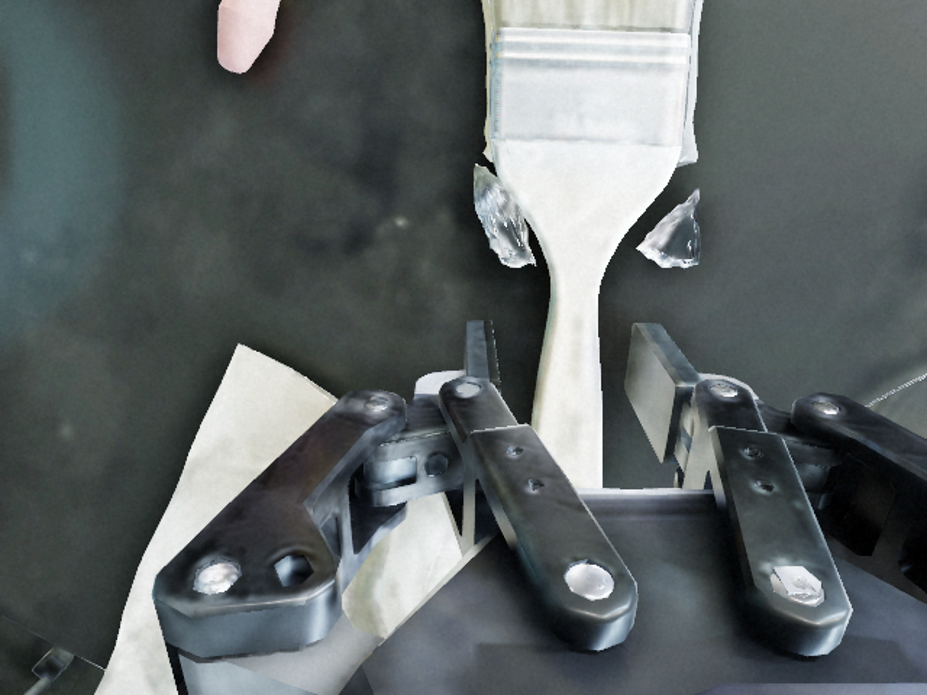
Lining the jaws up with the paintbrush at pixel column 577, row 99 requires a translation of 0 centimeters to the right and 7 centimeters up.
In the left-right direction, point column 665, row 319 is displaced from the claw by 3 centimeters to the right.
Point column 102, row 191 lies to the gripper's left.
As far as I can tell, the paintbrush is 16 centimeters from the camera.
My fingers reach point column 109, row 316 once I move 13 centimeters to the left, 1 centimeter up and 1 centimeter forward.
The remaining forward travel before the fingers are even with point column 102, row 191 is 2 centimeters.
